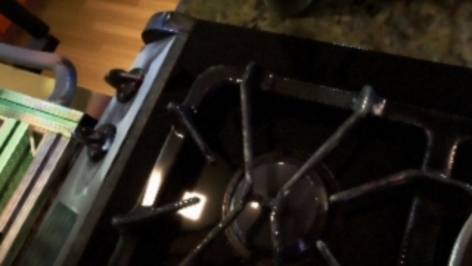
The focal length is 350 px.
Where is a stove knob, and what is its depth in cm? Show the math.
Pixel: (96, 141)
Edges: (85, 145), (114, 124)
Size in the image = sqrt((114 - 85)**2 + (145 - 124)**2) = 36 px
Physical size ~ 3.7 cm
Distance from the camera = focal length * physical size / size in the image = 350 * 3.7 / 36 = 36.0 cm
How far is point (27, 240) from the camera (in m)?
0.440
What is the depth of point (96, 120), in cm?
48.0
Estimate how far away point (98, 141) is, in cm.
36.3
